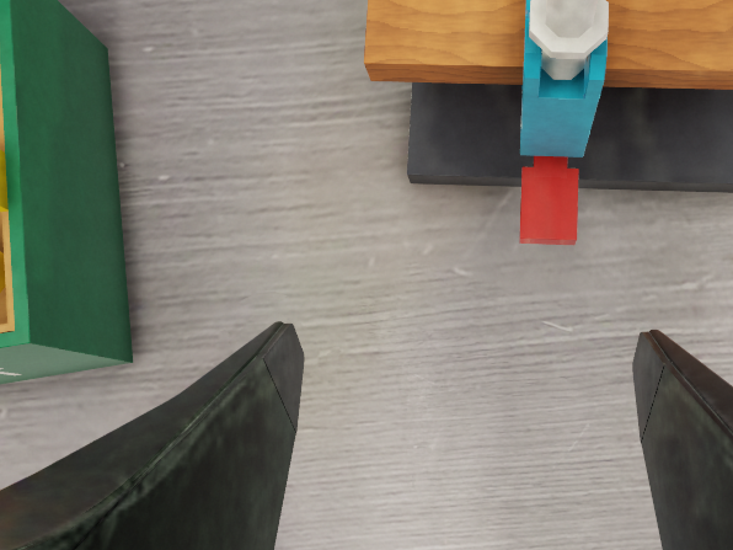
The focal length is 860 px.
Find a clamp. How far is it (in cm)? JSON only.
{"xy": [583, 14], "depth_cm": 20.8}
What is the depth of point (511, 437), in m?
0.368
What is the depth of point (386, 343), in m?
0.378
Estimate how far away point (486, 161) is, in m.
0.377
